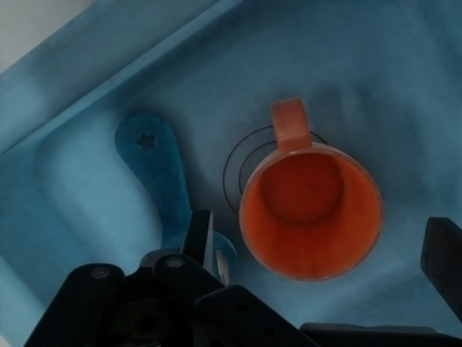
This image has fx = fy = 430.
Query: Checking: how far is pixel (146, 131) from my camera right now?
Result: Approximately 20.3 cm
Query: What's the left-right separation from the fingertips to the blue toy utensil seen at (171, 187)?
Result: 6.2 cm to the left
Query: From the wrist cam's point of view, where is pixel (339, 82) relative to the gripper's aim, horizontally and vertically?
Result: 1.6 cm to the right, 4.9 cm up
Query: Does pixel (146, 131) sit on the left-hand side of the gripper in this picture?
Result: Yes
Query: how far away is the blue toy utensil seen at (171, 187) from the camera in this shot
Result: Approximately 21.2 cm
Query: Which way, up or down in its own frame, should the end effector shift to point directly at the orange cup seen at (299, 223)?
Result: Down
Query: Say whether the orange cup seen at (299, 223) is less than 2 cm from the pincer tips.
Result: No
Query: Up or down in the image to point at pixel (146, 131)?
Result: Up
